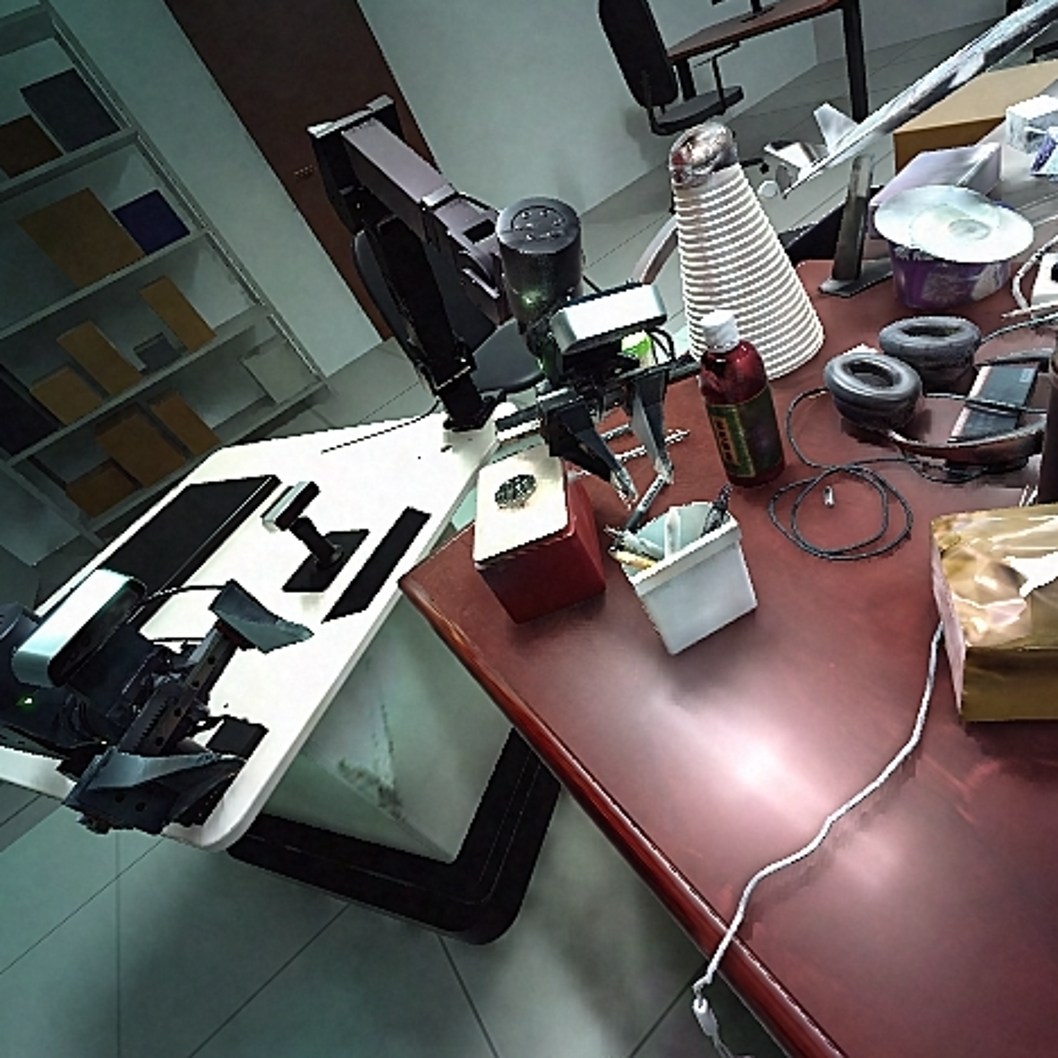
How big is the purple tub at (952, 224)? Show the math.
Real size: about 13.2 cm
Edge pixels: (941, 185), (975, 300)
Apparent size = sqrt((975 - 941)^2 + (300 - 185)^2) = 120 px
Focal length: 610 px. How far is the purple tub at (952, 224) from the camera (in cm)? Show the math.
Depth = focal length * real size / apparent size = 610 * 13.2 / 120 = 67.1 cm
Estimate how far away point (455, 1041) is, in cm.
96.3
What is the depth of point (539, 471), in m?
0.598
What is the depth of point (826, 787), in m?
0.375
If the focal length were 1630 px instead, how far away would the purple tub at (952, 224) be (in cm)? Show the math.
Depth = focal length * real size / apparent size = 1630 * 13.2 / 120 = 179.3 cm
